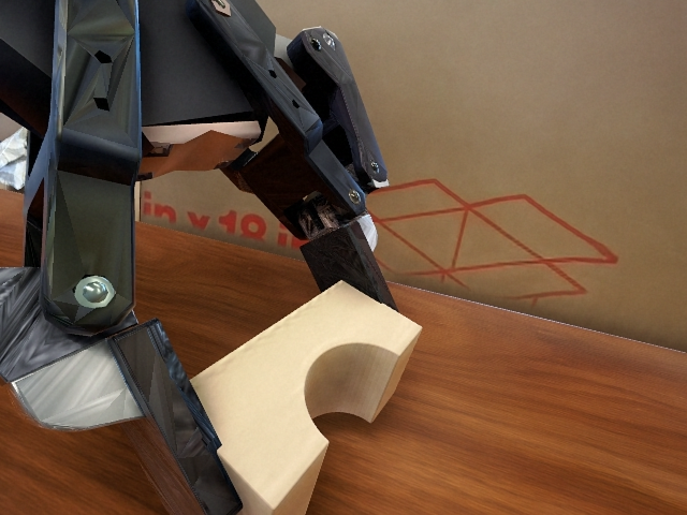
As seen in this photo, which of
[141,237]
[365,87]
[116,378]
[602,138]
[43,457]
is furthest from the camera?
[141,237]

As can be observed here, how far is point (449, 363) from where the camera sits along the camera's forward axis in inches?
6.02

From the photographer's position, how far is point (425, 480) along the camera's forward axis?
0.107 meters

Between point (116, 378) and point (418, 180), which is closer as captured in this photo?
point (116, 378)

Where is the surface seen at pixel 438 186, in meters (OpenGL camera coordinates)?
(0.056, 0.042, -0.211)

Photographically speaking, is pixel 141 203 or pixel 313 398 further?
pixel 141 203

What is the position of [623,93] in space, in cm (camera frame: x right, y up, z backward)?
(13.7, 8.0, -17.4)

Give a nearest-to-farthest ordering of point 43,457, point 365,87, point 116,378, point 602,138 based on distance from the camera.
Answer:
point 116,378 → point 43,457 → point 602,138 → point 365,87

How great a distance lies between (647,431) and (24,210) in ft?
0.644

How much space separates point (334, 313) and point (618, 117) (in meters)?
0.181

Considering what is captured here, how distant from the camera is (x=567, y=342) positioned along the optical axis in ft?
0.561

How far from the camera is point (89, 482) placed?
0.100 m

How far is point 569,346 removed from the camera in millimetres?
169

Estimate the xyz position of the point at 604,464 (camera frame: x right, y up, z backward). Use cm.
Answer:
(8.5, -6.7, -11.6)

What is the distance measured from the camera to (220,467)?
60 mm

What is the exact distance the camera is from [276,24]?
22.7 centimetres

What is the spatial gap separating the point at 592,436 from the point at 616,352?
62mm

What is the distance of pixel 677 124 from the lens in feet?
0.553

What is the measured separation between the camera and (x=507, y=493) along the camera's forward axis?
105mm

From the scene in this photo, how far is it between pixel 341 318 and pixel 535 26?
0.187 metres

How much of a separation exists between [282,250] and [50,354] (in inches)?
7.97

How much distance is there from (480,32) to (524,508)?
0.213 m

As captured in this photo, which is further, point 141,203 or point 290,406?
point 141,203
